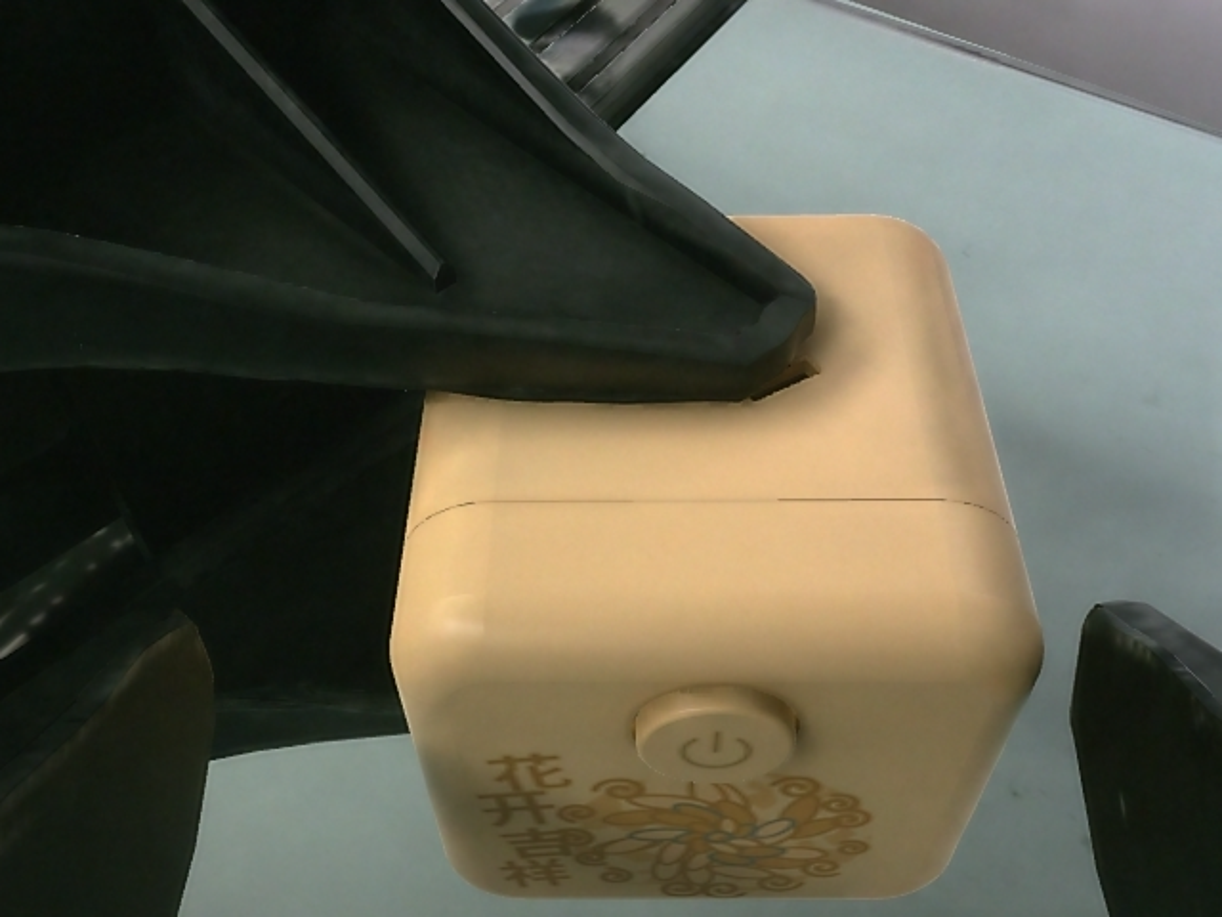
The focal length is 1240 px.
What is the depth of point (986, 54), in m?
0.575
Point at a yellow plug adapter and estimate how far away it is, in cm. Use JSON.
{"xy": [728, 663], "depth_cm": 10.2}
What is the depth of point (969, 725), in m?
0.109
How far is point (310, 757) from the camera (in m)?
0.339
